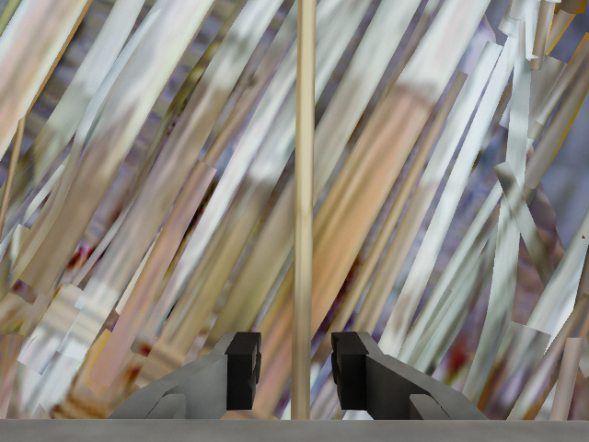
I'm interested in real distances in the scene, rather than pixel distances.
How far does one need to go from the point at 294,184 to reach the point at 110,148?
0.285ft

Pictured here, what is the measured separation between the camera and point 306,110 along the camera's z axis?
82 millimetres

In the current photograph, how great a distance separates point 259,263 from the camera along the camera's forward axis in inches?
3.32

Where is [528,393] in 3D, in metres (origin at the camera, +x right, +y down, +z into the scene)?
(0.085, 0.062, 0.069)

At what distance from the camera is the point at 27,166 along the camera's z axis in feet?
0.306

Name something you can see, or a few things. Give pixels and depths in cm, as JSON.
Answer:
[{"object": "pale reed strip", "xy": [306, 250], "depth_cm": 8.1}]

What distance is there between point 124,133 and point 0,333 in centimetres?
11.4

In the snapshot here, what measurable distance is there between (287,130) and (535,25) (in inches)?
4.31

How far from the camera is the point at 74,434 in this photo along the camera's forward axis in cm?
3.0

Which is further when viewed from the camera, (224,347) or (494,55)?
(494,55)

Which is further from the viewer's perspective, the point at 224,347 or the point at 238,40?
the point at 238,40

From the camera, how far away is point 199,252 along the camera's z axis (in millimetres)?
91

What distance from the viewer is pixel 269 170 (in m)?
0.088

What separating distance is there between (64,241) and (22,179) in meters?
0.039

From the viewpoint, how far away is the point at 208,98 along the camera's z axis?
0.295 ft

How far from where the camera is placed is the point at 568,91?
8.6 centimetres

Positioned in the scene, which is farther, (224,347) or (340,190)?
(340,190)

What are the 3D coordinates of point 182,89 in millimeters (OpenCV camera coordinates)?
(-57, -67, 98)
